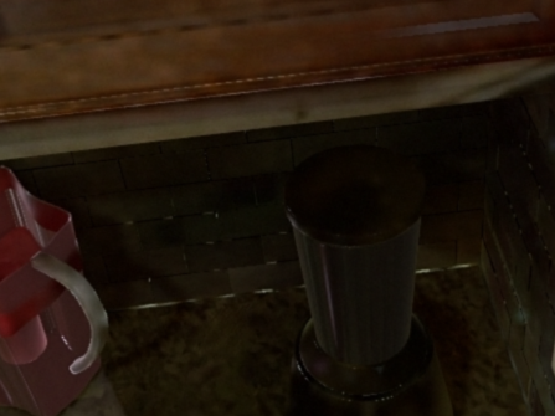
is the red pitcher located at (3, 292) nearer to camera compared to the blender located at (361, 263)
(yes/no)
no

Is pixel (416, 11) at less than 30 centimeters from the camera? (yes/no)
no

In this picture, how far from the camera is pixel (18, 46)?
about 64.7 centimeters

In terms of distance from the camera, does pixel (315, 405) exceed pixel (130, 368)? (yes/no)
no

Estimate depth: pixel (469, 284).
about 122.2 centimeters

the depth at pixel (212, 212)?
about 115.6 centimeters

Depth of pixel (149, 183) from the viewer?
about 112.1 centimeters

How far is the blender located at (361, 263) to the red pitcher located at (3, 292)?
about 37.6 centimeters

